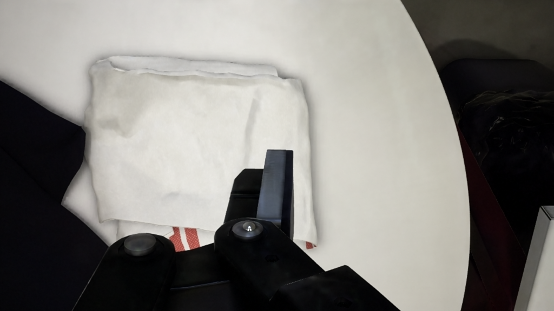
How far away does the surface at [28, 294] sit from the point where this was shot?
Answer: 22.6 in
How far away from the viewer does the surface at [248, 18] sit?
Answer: 18.7 in
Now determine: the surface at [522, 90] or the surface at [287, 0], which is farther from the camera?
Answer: the surface at [522, 90]
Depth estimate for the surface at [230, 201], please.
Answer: 5.4 in
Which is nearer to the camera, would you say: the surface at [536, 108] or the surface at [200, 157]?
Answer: the surface at [200, 157]
